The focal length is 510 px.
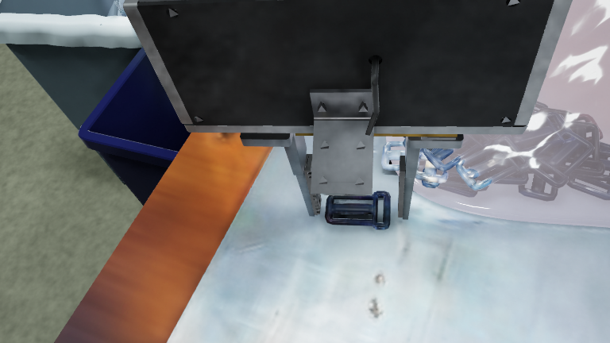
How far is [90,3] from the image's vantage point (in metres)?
1.183

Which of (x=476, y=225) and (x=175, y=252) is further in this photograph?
(x=175, y=252)

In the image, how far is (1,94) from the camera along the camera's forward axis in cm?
162.1

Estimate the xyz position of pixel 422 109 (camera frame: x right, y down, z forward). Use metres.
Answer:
(0.051, -0.027, 0.223)

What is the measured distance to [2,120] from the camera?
5.099 feet

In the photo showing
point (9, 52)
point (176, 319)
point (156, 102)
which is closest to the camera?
point (176, 319)

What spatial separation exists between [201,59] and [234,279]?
16.7 cm

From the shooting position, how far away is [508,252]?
319 mm

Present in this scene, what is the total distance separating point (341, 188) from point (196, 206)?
0.180 m

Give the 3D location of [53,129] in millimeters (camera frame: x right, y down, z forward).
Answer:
(-737, -122, 1504)

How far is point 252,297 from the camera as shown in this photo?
1.064ft

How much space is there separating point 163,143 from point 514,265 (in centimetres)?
69.2

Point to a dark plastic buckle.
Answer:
[331,206]

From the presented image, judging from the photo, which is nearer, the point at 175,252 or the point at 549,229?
the point at 549,229

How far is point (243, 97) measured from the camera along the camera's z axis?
9.04 inches

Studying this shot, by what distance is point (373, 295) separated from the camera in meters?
0.315

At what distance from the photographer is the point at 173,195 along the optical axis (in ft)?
1.261

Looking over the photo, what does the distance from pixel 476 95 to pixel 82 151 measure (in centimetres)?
141.3
